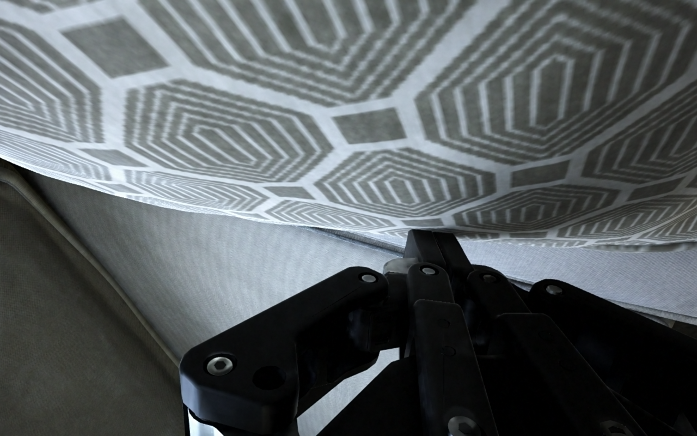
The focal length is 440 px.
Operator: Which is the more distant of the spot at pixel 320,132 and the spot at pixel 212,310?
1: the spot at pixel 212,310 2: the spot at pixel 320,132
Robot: 1
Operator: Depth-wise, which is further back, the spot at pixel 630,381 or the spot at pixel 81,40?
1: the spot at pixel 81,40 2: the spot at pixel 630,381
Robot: 2
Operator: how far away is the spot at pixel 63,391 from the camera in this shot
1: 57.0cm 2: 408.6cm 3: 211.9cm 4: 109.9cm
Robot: 1
